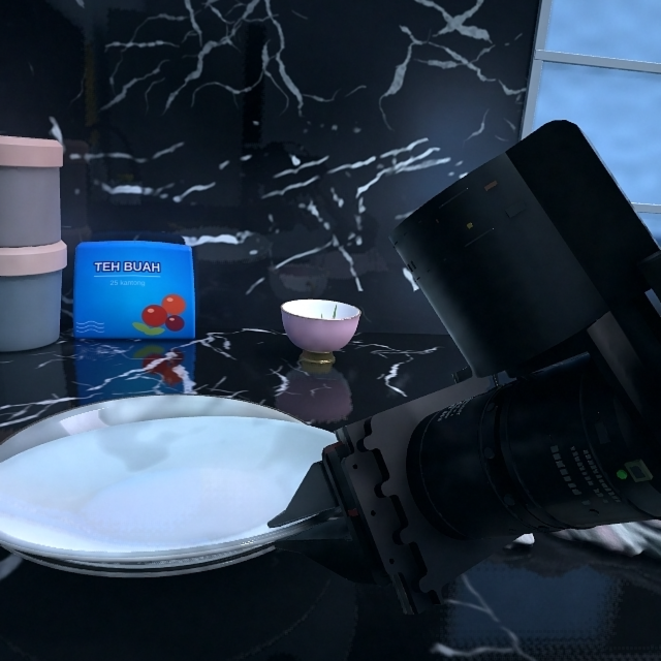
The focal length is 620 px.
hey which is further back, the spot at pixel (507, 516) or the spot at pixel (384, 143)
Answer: the spot at pixel (384, 143)
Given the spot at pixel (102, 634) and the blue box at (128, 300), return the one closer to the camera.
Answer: the spot at pixel (102, 634)
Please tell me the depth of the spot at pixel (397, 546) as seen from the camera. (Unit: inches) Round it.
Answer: about 10 in
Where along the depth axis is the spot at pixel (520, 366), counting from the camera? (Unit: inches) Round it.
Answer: about 8 in
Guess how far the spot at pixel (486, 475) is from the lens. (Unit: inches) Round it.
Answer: about 9 in
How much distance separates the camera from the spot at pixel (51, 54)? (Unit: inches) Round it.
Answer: about 28 in
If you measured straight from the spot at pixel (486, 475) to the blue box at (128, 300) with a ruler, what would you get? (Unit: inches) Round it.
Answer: about 24 in
